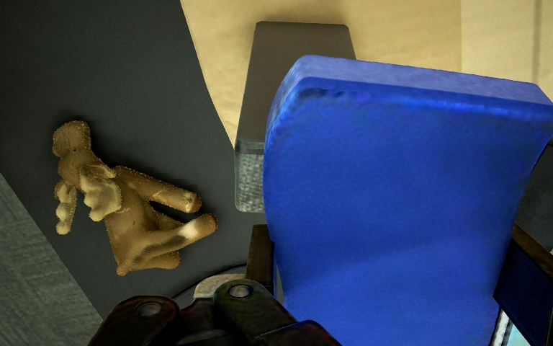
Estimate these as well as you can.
Input: Which of the two, the brown plush toy at <133, 238> or the point at <316, 328>, is further from the camera?
Output: The brown plush toy at <133, 238>
Input: Find the real distance, not the image one, between the brown plush toy at <133, 238> and the point at <127, 326>.
Output: 21.1 inches
Input: How far into the scene is the point at <510, 294>, counting from the camera?
Output: 5.8 inches
Input: Identify whichever of the point at <387, 110> and the point at <535, 6> lies farther from the camera.
Output: The point at <535, 6>
Input: in the picture how much farther away the point at <380, 6> is than the point at <127, 326>
Output: 6.9 inches
Input: How far is the point at <508, 159> from me, looking through this camera?
Output: 5.2 inches
